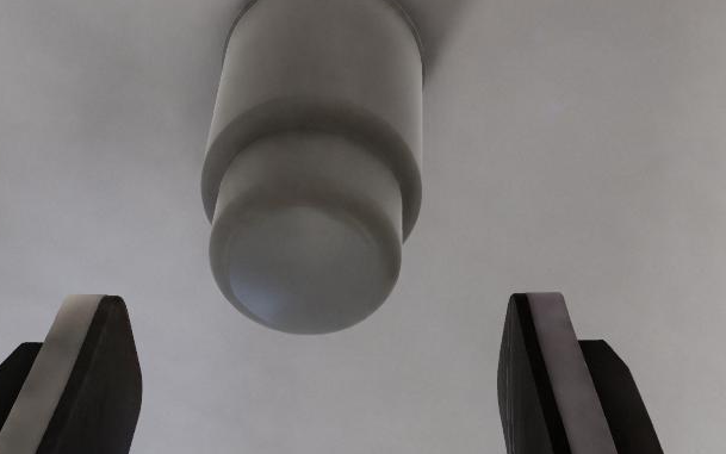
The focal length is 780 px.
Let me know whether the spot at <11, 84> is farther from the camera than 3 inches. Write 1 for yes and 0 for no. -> 1
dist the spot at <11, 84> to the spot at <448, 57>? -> ~3.9 inches
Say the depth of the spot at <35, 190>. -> ~7.6 inches
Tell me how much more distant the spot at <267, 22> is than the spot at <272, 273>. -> ~1.3 inches
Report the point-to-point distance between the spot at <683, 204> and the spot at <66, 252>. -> ~6.3 inches
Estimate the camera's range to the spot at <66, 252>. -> ~8.1 inches
